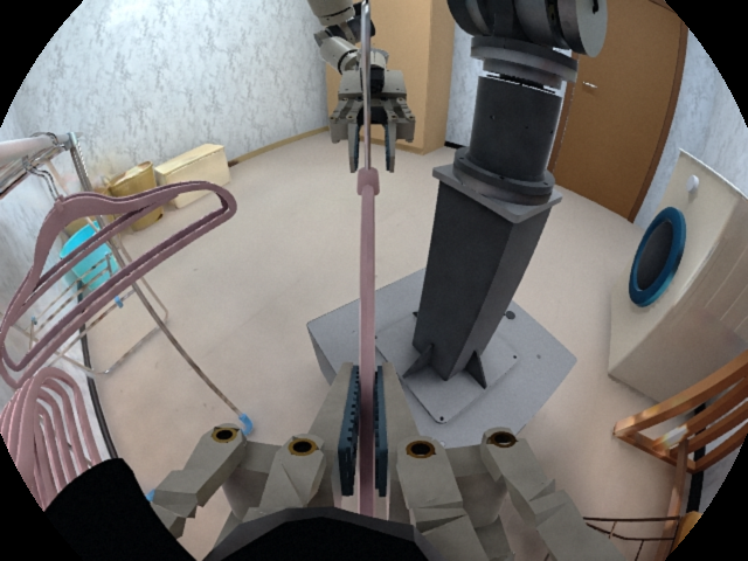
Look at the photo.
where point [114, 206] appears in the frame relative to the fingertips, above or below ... above
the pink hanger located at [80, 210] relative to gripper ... left by 0.30 m, up by 0.11 m, forward by 0.06 m
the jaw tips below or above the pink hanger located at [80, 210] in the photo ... below
